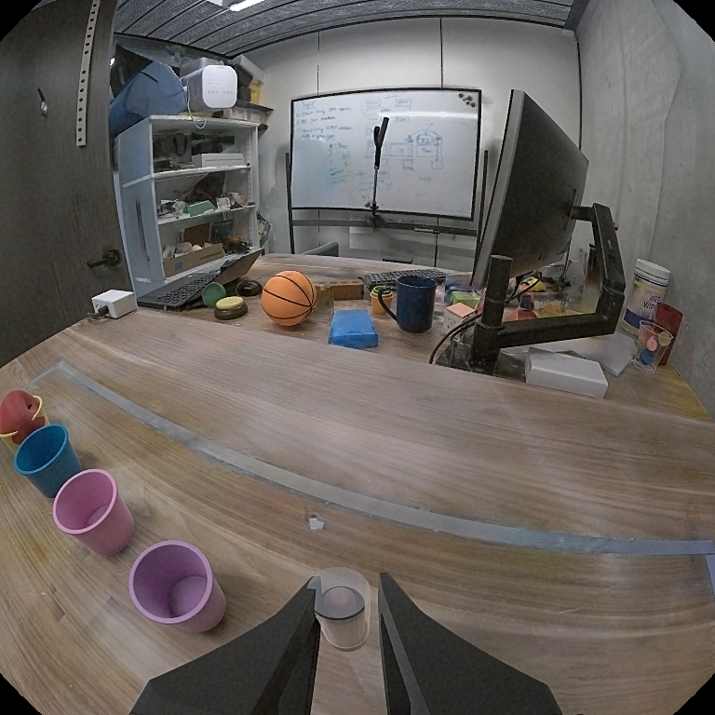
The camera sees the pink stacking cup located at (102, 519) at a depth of 179 millimeters.
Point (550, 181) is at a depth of 522 millimeters.
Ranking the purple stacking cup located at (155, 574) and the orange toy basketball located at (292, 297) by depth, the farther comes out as the orange toy basketball.
